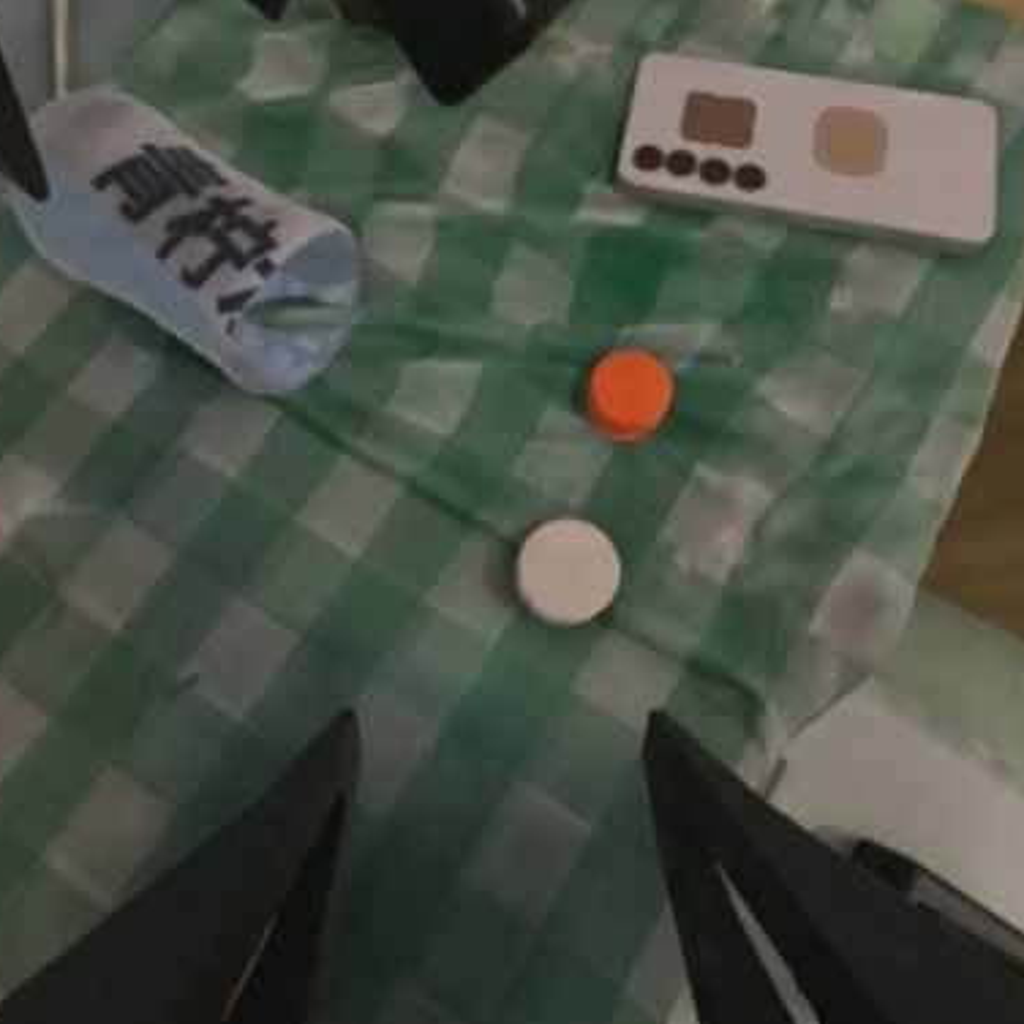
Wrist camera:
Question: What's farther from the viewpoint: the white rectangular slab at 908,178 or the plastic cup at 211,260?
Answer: white rectangular slab

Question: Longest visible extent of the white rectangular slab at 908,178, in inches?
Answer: 6.4

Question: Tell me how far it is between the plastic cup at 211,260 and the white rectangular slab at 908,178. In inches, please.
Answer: 11.4

